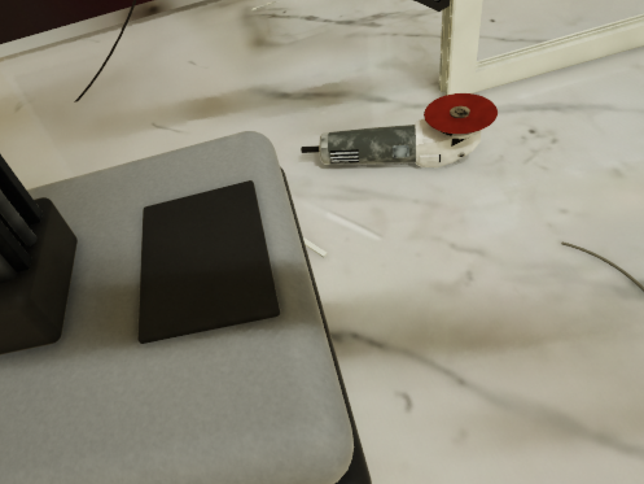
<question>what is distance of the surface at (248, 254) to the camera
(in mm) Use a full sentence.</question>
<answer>The distance between the lens and the surface at (248, 254) is 546 mm.</answer>
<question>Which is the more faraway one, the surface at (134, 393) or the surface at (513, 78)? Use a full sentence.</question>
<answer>For the surface at (134, 393) versus the surface at (513, 78), the deeper object is the surface at (513, 78).</answer>
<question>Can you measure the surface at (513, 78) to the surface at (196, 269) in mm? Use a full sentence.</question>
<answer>A string stretched from the surface at (513, 78) to the surface at (196, 269) would measure 732 mm.</answer>
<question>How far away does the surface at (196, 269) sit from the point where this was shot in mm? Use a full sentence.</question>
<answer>The estimated depth of the surface at (196, 269) from the camera is 540 mm.</answer>
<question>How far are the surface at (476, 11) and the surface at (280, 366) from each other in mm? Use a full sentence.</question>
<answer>From the surface at (476, 11) to the surface at (280, 366) it is 690 mm.</answer>
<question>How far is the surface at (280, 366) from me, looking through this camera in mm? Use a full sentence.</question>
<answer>The distance from the camera to the surface at (280, 366) is 470 mm.</answer>
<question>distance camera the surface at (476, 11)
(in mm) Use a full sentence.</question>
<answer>In camera coordinates, the surface at (476, 11) has a depth of 866 mm.</answer>
